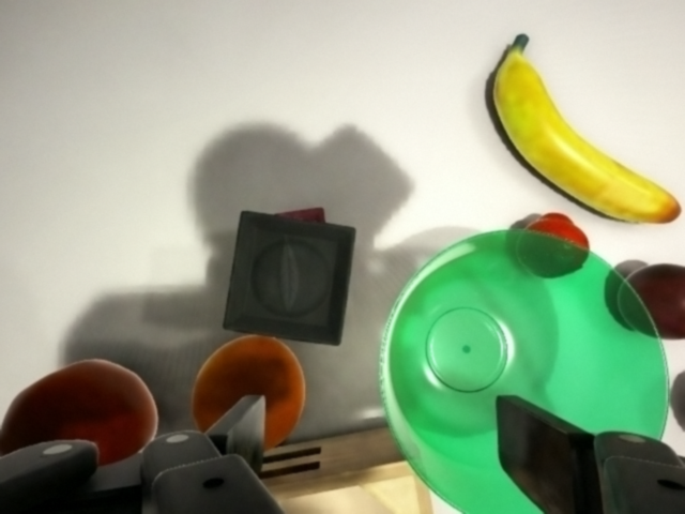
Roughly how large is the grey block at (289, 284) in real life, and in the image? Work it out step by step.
Actual size: about 5.6 cm
Opposite edges: (281, 338), (299, 218)
Size in pixels = sqrt((299 - 281)^2 + (338 - 218)^2) = 121 px
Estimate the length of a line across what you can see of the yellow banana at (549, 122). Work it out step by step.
Actual size: about 15.6 cm
Opposite edges: (499, 68), (640, 222)
Size in pixels = sqrt((640 - 499)^2 + (222 - 68)^2) = 209 px
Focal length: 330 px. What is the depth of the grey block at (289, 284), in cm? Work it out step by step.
Depth = focal length * actual size / size in pixels = 330 * 5.6 / 121 = 15.3 cm
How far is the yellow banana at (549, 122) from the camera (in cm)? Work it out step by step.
Depth = focal length * actual size / size in pixels = 330 * 15.6 / 209 = 24.6 cm
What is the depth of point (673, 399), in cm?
25.5
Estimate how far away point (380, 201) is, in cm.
27.0
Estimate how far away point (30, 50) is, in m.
0.281
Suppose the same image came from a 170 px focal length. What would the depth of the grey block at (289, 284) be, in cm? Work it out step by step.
Depth = focal length * actual size / size in pixels = 170 * 5.6 / 121 = 7.9 cm
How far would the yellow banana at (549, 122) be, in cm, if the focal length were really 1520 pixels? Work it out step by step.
Depth = focal length * actual size / size in pixels = 1520 * 15.6 / 209 = 113.5 cm
